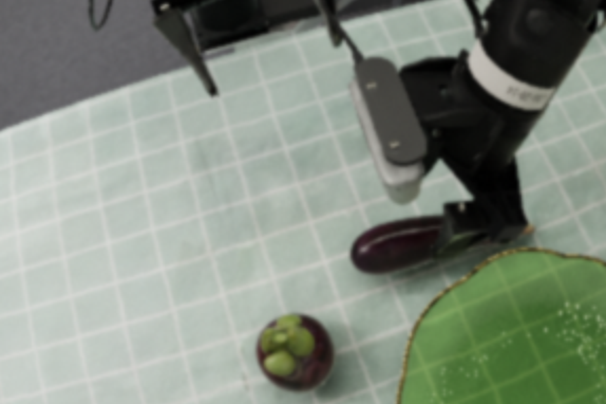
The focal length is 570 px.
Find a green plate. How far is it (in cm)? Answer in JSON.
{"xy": [495, 377], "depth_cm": 45.0}
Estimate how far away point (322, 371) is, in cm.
41.5
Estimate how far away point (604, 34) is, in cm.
62.5
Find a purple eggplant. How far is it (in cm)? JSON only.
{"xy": [406, 252], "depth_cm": 46.0}
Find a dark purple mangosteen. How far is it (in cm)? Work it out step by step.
Pixel: (290, 354)
Edge pixels: (268, 324), (325, 381)
Size in the image = sqrt((325 - 268)^2 + (381 - 324)^2) = 81 px
Physical size: about 6.3 cm
Distance from the camera = focal length * physical size / size in the image = 570 * 6.3 / 81 = 44.3 cm
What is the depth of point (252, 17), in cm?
59.7
